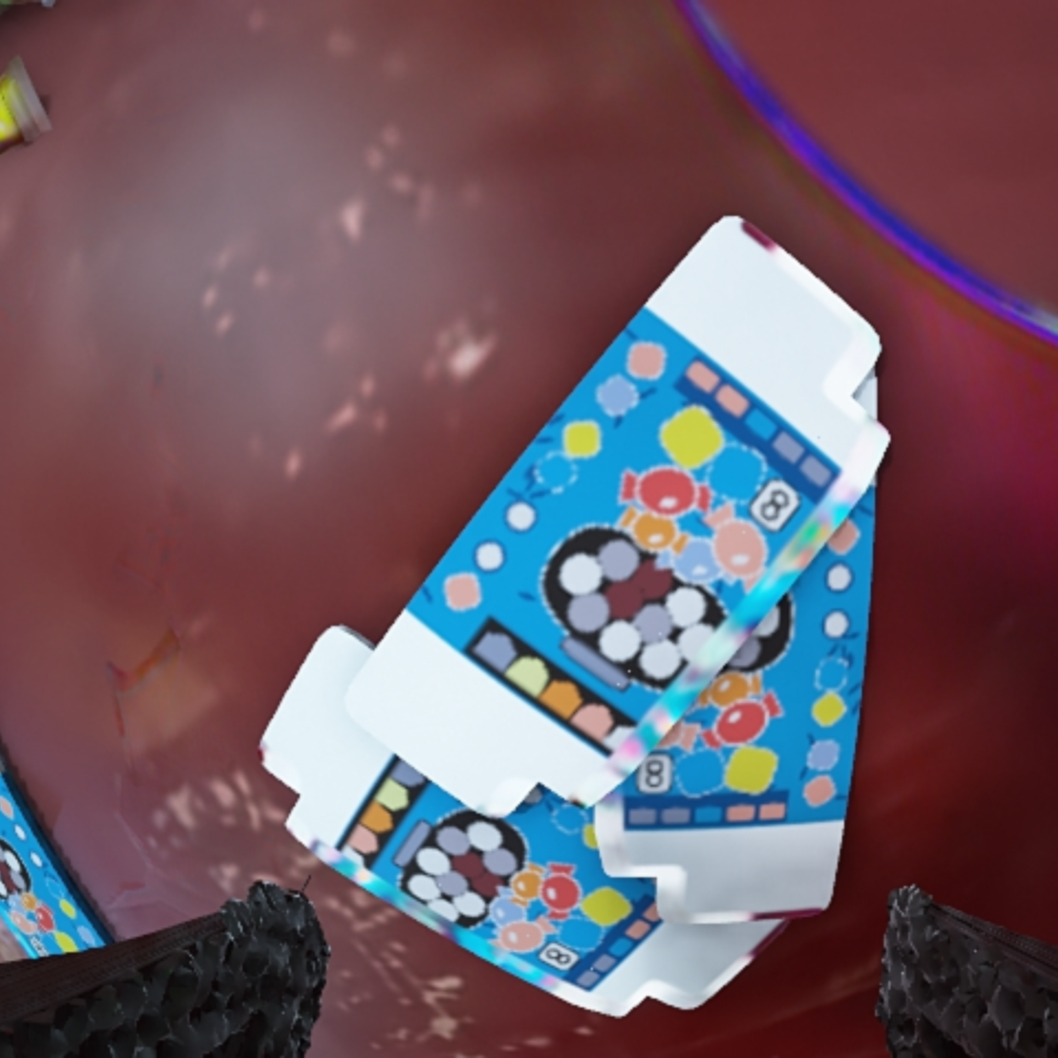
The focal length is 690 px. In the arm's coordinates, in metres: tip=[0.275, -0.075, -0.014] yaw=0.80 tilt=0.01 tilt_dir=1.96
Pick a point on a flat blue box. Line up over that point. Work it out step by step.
Flat blue box: at (598, 567)
Going straight down, the gripper lands at: (601, 747)
Error right in the image ≈ 0.000 m
Error up in the image ≈ 0.039 m
Image right, in the arm's axes = (cos(yaw), sin(yaw)) = (cos(0.80), sin(0.80)) = (0.697, 0.717)
Image up, in the arm's axes = (-sin(yaw), cos(yaw)) = (-0.717, 0.697)
Move = error right × image right + error up × image up = 0.000 × (0.697, 0.717) + 0.039 × (-0.717, 0.697) = (-0.028, 0.027) m
New position = tip + move = (0.275, -0.075) + (-0.028, 0.027) = (0.247, -0.048) m
Distance to move = √((-0.028)² + 0.027²) = 0.039 m
Lined up to begin with (within 0.02 m)? 0.039 ≥ 0.02, so no
